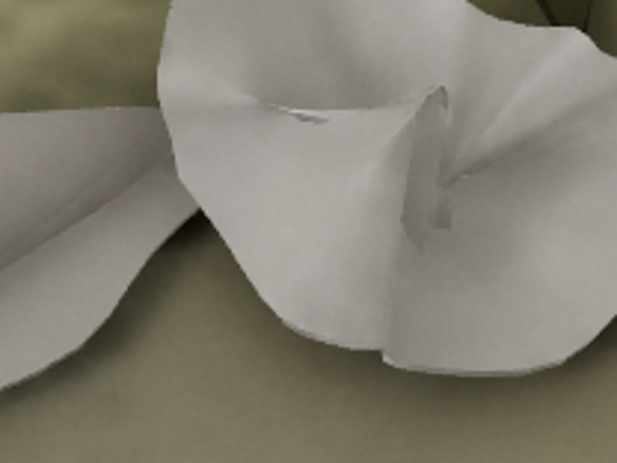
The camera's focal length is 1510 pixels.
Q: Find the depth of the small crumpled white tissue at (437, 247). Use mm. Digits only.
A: 156
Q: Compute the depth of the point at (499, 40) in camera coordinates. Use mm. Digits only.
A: 169
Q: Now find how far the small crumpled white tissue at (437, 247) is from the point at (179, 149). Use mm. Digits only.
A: 28
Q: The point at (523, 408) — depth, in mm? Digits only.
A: 154
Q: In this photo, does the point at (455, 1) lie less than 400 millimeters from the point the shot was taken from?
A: yes
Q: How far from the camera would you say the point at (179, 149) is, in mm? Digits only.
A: 153
